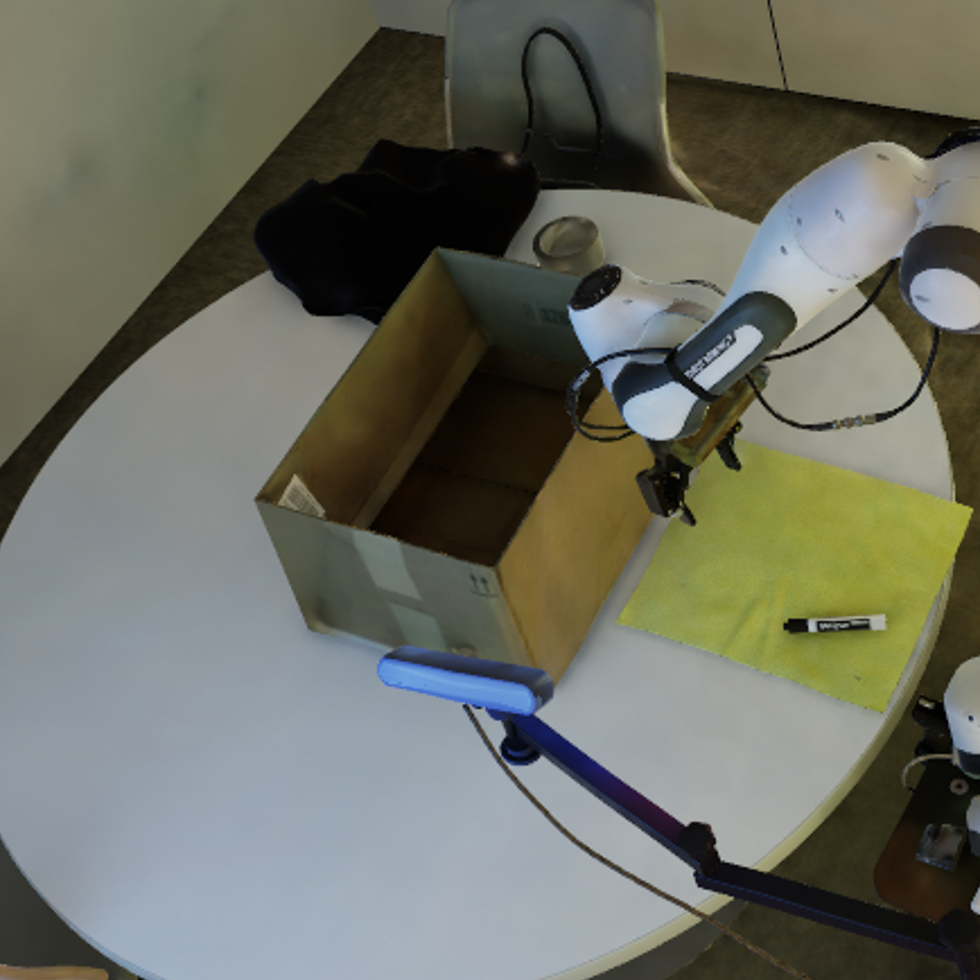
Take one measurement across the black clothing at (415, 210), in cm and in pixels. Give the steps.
Physical size ~ 43.6 cm
Endpoints: (282, 284), (521, 153)
Size in pixels = sqrt((521 - 282)**2 + (284 - 153)**2) = 273 px
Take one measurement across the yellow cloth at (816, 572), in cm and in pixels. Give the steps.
Physical size ~ 35.8 cm
Endpoints: (671, 523), (928, 611)
Size in pixels = sqrt((928 - 671)**2 + (611 - 523)**2) = 272 px
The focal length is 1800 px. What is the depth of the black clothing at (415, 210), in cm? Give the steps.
Distance = focal length * physical size / size in pixels = 1800 * 43.6 / 273 = 287.5 cm
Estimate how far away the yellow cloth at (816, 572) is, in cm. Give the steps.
Distance = focal length * physical size / size in pixels = 1800 * 35.8 / 272 = 236.9 cm
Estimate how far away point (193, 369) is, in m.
2.844
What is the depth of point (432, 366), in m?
2.464
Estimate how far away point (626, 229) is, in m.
2.810
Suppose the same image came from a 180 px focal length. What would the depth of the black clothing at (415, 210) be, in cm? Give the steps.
Distance = focal length * physical size / size in pixels = 180 * 43.6 / 273 = 28.7 cm
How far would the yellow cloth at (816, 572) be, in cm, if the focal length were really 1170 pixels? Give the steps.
Distance = focal length * physical size / size in pixels = 1170 * 35.8 / 272 = 154.0 cm
